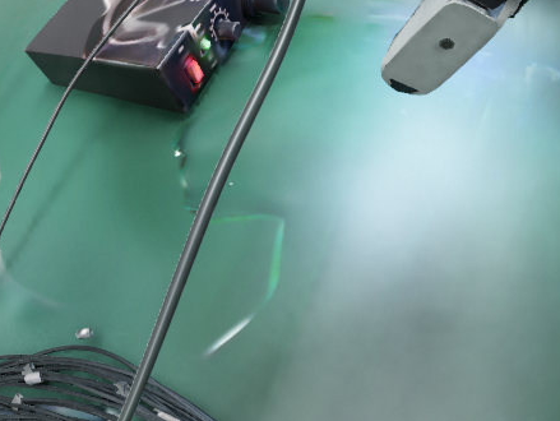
Input: How far is the surface at (416, 142) from where the picture was taken (inches)? Roughly is fine.
Output: 11
Input: If I'm looking through this camera, how far away is the surface at (24, 3) (inches)? Roughly is fine.
Output: 21
Input: What is the depth value of the surface at (519, 401) (inches)? Roughly is fine.
Output: 8
Input: I want to know how far the surface at (456, 36) is from the camera. (in inches) Roughly is fine.
Output: 4
Input: Looking at this photo, what's the depth of the surface at (151, 239) (inches)? Roughly is fine.
Output: 12
Input: Give the 3D distance separating the surface at (519, 401) and the surface at (456, 36). (in inches) Roughly is fine.
Output: 8
Input: Give me the range from the camera to the surface at (171, 355). (in inches) Roughly is fine.
Output: 10
